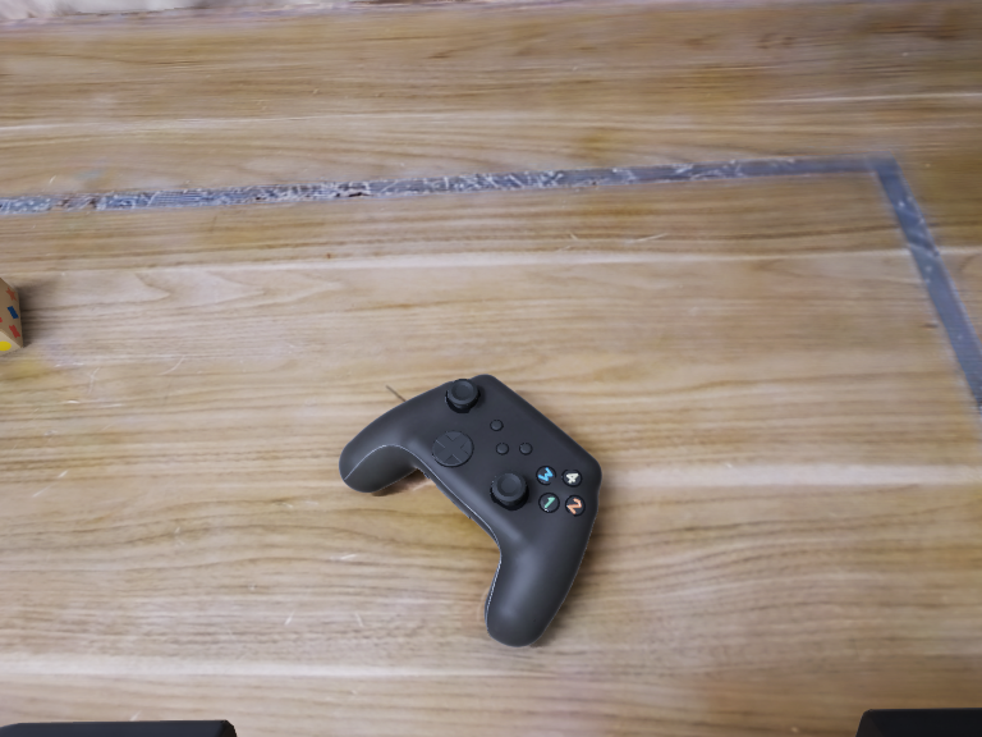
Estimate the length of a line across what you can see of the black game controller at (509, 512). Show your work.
Physical size ≈ 13.8 cm
Edges: (404, 401), (573, 580)
Size in the image = √((573 - 404)² + (580 - 401)²) = 246 px
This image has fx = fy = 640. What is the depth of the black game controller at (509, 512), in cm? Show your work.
Depth = focal length × physical size / size in the image = 640 × 13.8 / 246 = 35.9 cm
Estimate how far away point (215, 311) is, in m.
0.476
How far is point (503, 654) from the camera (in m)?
0.348
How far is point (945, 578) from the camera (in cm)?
35.6
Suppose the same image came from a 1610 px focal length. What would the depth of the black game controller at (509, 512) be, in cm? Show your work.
Depth = focal length × physical size / size in the image = 1610 × 13.8 / 246 = 90.3 cm
